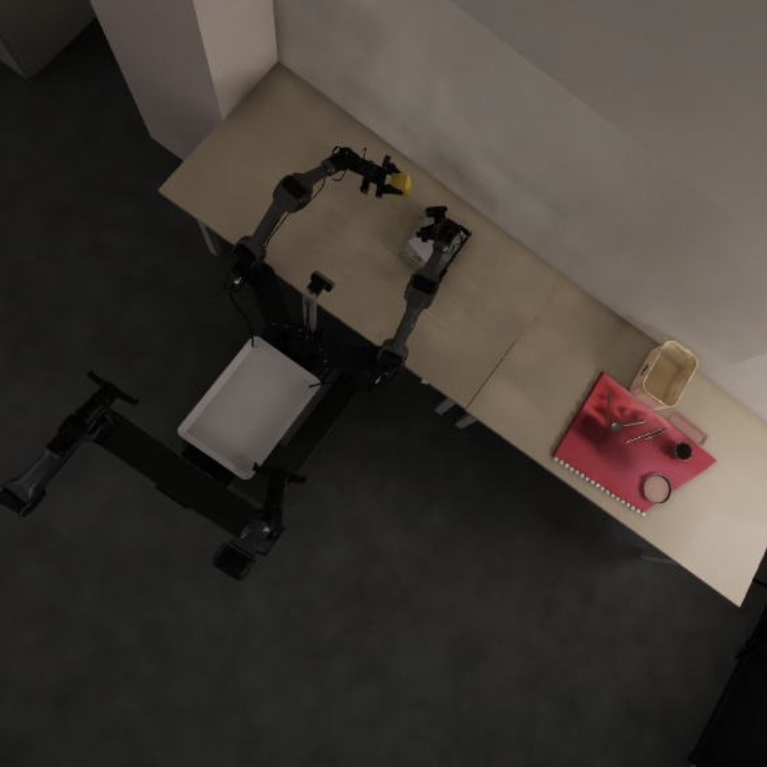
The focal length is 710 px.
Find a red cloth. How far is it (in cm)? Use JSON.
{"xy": [610, 461], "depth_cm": 272.8}
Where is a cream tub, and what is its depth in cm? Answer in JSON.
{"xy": [675, 366], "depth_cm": 287.0}
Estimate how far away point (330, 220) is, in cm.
267.1
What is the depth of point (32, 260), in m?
3.130
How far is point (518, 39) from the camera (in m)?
1.888
